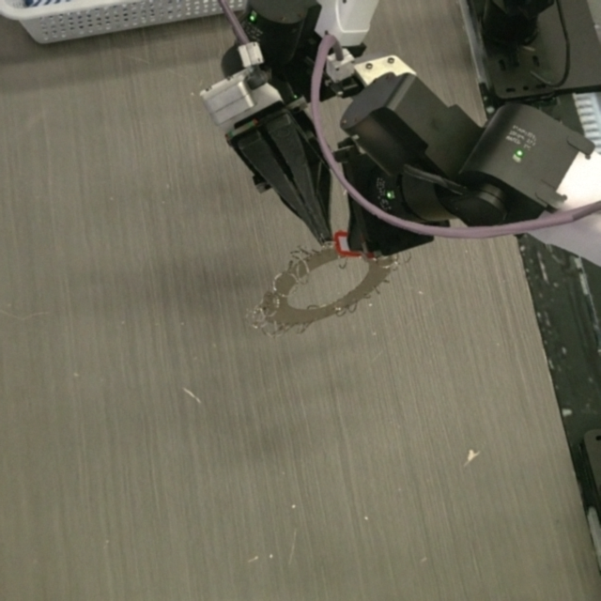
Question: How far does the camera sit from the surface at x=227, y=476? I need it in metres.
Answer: roughly 1.48m

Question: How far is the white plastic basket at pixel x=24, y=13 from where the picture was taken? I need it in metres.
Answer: roughly 1.61m

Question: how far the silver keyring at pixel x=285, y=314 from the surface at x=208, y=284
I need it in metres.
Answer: roughly 0.18m

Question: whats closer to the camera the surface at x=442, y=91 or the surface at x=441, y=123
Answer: the surface at x=441, y=123

